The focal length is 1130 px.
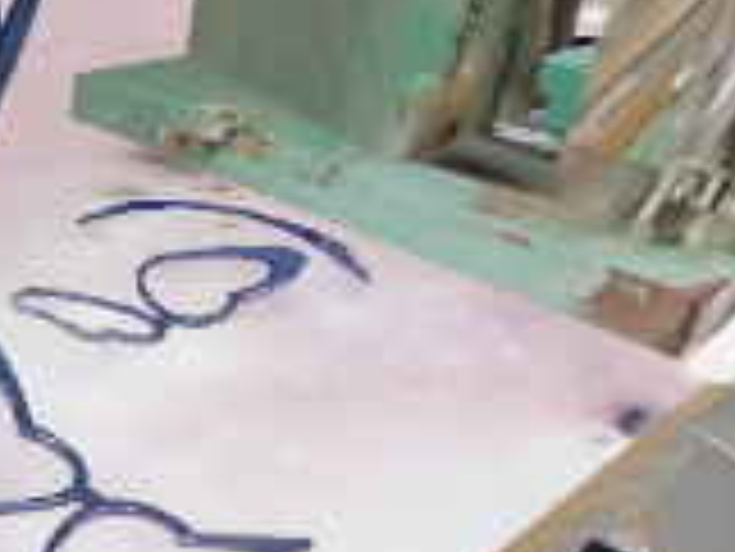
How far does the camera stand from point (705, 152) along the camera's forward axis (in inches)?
23.59

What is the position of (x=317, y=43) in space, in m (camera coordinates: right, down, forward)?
(-0.033, -0.132, 0.672)

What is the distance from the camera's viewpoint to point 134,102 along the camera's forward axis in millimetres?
660

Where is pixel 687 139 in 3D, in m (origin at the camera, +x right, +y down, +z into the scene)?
(0.145, -0.063, 0.601)

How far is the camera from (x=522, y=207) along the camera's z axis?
0.599 meters

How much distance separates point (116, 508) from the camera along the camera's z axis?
31.9 cm

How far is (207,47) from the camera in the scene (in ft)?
2.503

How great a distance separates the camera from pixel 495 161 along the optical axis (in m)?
0.672

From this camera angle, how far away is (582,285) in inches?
21.50

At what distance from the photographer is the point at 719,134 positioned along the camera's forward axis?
0.595 m

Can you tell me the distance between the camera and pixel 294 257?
48.8 cm
